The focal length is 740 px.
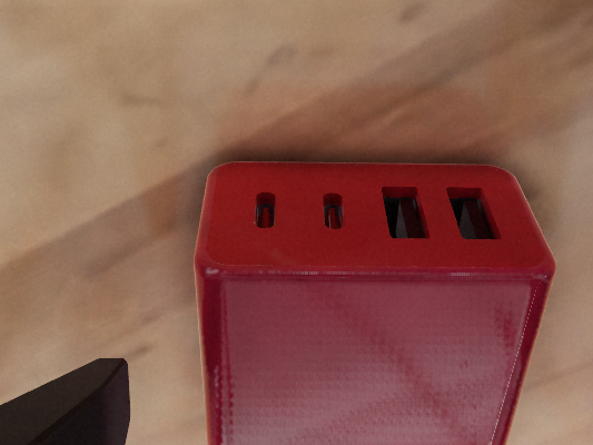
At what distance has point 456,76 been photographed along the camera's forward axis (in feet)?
0.340

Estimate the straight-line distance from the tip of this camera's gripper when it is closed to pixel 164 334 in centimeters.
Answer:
4.1

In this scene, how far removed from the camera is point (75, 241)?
0.392 feet

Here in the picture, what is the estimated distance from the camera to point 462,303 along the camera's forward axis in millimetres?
91

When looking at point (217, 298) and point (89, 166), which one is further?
point (89, 166)

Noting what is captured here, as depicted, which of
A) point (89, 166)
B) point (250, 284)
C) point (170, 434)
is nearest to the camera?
point (250, 284)

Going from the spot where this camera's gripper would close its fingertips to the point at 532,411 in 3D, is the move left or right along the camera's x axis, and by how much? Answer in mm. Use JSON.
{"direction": "right", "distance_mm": 34}

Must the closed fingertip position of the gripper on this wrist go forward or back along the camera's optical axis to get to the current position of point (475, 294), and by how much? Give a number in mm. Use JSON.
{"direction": "back", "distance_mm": 19}

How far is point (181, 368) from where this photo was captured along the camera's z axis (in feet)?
0.448

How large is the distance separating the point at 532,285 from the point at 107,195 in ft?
0.209

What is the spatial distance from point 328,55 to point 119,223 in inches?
1.68

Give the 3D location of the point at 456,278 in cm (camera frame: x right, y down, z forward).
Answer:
(1.9, 0.7, 8.9)

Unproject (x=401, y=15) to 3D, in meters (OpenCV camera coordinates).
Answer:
(0.014, -0.028, 0.099)

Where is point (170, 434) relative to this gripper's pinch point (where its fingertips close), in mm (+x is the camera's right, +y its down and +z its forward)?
(-36, 16, 37)

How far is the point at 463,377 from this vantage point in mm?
99

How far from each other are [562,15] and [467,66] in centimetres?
1.4

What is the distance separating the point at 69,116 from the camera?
0.350 ft

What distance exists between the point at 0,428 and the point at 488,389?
0.061 meters

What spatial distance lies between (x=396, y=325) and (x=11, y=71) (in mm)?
63

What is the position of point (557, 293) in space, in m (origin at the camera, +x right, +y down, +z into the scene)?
(0.045, 0.012, 0.127)

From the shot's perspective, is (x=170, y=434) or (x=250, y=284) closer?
(x=250, y=284)

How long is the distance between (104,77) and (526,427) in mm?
104

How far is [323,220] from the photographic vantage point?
0.098m

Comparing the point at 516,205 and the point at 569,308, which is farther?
the point at 569,308

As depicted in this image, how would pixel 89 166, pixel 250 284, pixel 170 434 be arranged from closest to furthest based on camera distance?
pixel 250 284 → pixel 89 166 → pixel 170 434

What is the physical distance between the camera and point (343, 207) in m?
0.101

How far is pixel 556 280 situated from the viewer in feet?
0.411
